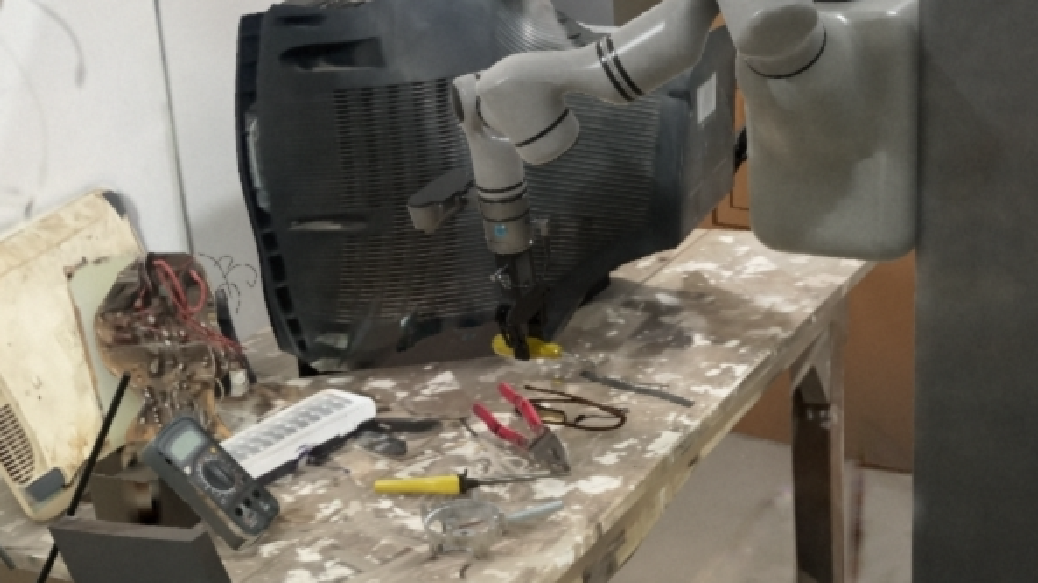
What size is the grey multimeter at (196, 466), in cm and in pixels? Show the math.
True size ≈ 15.0 cm
Opposite edges: (160, 430), (262, 532)
Size in pixels = √((262 − 160)² + (532 − 430)²) = 144 px
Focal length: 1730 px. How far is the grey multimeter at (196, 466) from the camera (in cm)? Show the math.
Distance = focal length × true size ÷ size in pixels = 1730 × 15.0 ÷ 144 = 180.2 cm
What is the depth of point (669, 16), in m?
1.656
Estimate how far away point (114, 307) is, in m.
2.006
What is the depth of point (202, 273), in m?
2.137
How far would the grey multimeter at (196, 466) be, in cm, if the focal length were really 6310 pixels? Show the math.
Distance = focal length × true size ÷ size in pixels = 6310 × 15.0 ÷ 144 = 657.3 cm
